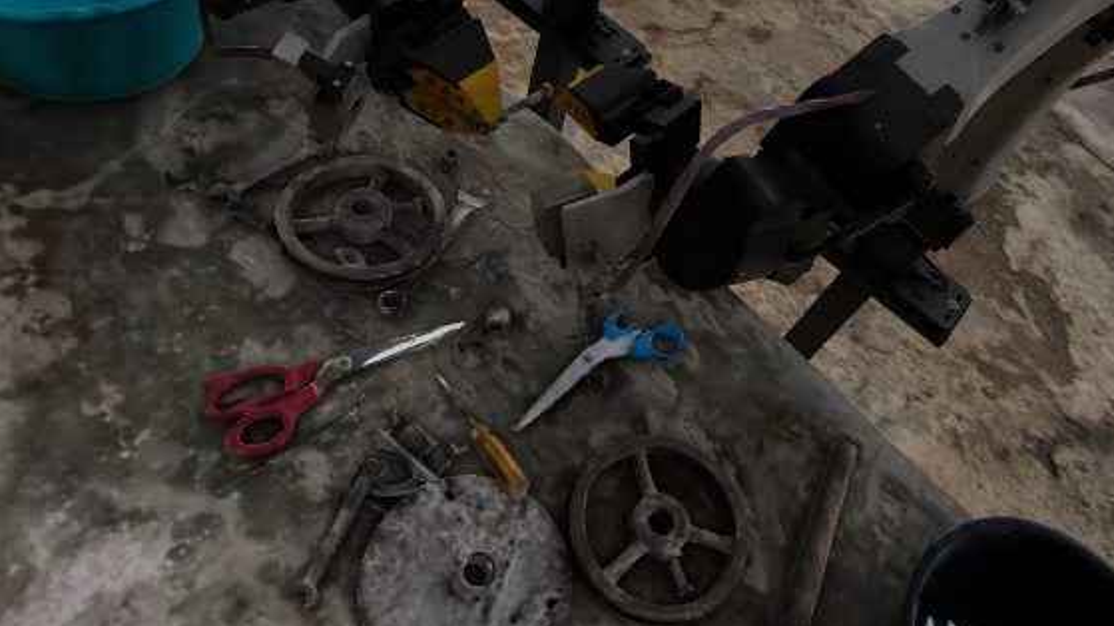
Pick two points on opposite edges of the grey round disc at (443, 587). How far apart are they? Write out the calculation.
Actual size ≈ 15.4 cm
Edges: (359, 587), (571, 587)
Size in the image = 571 − 359 = 212 px
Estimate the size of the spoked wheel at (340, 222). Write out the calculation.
Actual size ≈ 14.7 cm
Edges: (275, 222), (446, 222)
Size in the image = 446 − 275 = 171 px
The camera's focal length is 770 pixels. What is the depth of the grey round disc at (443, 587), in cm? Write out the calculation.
Depth = focal length × actual size / size in the image = 770 × 15.4 / 212 = 55.9 cm
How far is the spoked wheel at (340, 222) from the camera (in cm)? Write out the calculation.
Depth = focal length × actual size / size in the image = 770 × 14.7 / 171 = 66.2 cm
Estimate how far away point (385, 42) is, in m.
0.522
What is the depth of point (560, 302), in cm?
73.0
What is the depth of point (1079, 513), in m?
1.294
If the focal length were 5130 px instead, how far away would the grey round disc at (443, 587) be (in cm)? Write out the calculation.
Depth = focal length × actual size / size in the image = 5130 × 15.4 / 212 = 372.7 cm
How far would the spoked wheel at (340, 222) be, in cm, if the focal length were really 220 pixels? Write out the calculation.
Depth = focal length × actual size / size in the image = 220 × 14.7 / 171 = 18.9 cm
